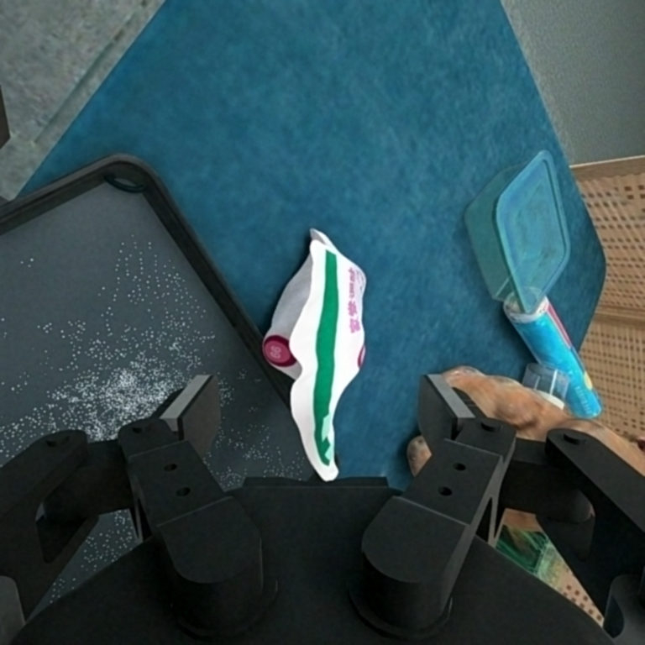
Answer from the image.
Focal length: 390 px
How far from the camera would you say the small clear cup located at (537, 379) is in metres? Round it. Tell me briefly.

Estimated at 0.51 meters.

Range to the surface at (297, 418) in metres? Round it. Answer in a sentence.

It's roughly 0.18 meters from the lens.

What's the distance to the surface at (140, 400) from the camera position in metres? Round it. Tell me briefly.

Somewhere near 0.24 meters.

